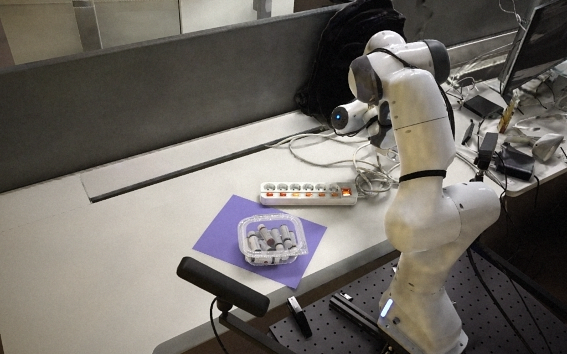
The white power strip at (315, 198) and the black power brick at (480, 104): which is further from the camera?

the black power brick

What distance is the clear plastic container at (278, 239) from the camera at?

1.39 m

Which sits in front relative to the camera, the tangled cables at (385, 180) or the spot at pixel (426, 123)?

the spot at pixel (426, 123)

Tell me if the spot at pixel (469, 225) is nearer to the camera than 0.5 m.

no

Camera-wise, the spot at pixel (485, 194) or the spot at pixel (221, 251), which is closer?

the spot at pixel (485, 194)

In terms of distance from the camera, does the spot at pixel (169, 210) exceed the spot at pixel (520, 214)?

no

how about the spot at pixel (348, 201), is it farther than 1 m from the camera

yes

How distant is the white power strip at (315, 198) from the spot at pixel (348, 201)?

0.11 m

